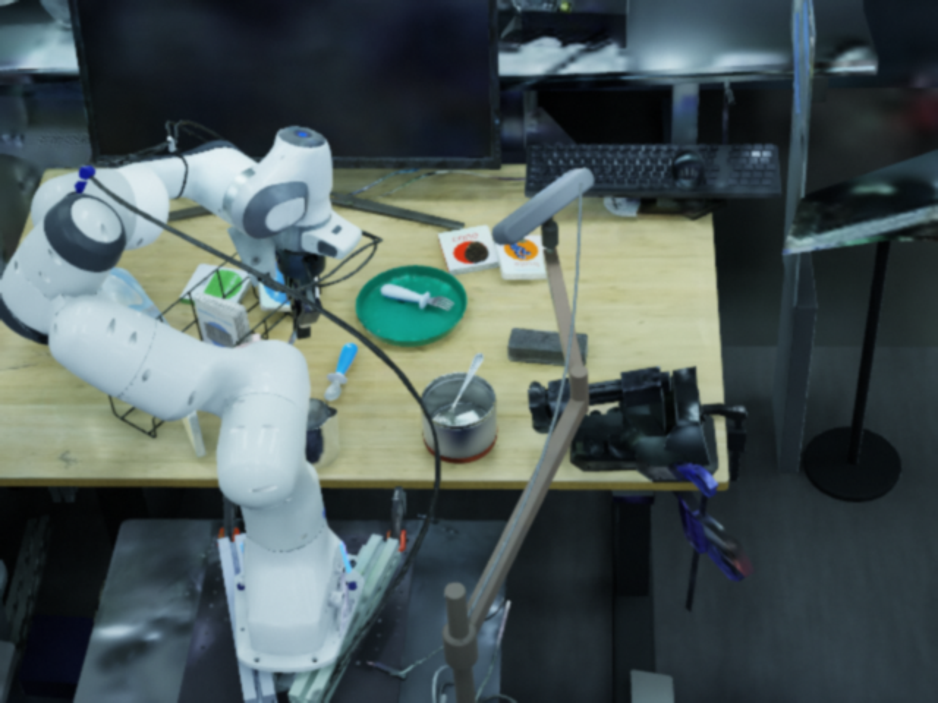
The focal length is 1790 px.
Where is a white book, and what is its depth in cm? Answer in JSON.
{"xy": [465, 251], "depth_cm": 306.1}
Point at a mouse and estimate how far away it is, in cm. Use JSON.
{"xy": [680, 170], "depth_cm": 305.6}
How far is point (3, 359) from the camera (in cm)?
294.9
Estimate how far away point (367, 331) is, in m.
2.951
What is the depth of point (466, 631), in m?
2.043
